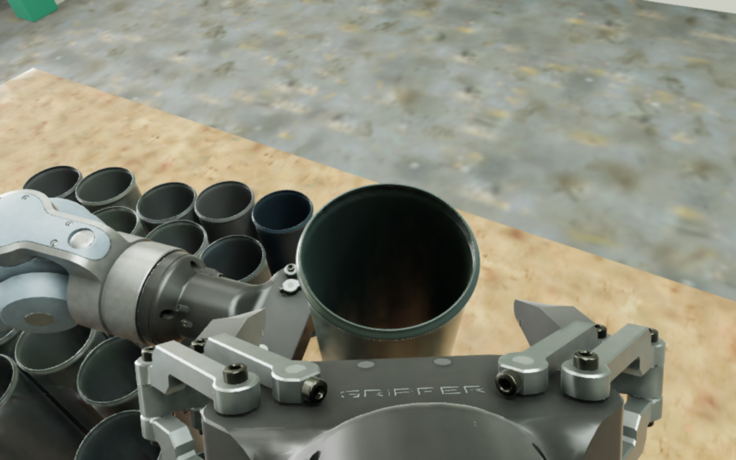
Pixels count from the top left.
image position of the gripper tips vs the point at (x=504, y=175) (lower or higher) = lower
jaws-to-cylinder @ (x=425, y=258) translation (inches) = right: 1 / up: 0 / forward: 3
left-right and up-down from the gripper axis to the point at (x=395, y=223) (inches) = right: 0 / up: 1
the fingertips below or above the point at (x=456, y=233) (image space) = below
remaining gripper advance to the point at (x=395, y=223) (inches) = 3
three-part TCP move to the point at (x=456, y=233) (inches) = right: 1 / up: 1 / forward: 2
